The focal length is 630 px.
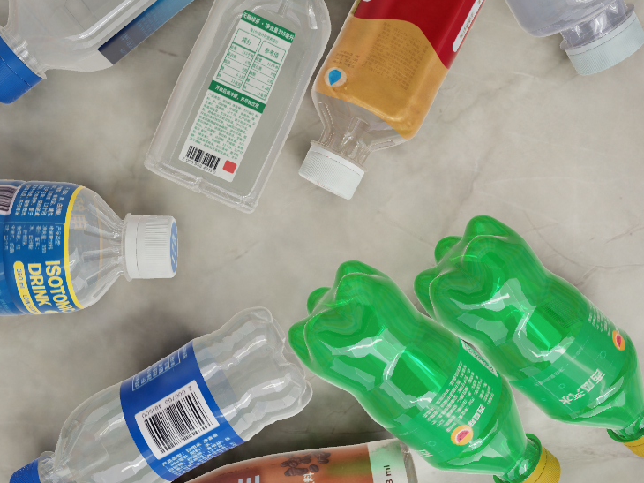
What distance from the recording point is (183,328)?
13.65 inches

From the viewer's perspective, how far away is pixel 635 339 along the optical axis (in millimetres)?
379

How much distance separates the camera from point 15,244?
0.271 m

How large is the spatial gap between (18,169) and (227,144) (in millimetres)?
126

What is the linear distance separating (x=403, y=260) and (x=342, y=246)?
36 mm

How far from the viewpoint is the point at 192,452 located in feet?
0.975

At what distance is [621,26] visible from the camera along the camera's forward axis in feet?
1.038

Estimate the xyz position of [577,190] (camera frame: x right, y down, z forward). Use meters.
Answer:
(0.149, -0.030, 0.368)

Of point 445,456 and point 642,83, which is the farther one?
point 642,83

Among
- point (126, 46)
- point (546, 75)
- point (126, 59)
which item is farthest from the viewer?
point (546, 75)

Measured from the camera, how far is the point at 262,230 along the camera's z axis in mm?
348

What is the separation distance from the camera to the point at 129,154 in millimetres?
337

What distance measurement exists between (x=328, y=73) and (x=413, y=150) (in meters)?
0.081

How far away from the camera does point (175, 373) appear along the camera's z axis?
0.300 metres

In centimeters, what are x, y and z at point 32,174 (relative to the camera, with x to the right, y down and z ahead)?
(-15.4, -3.6, 33.2)

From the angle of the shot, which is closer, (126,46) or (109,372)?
(126,46)

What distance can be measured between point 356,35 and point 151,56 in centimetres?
11.5
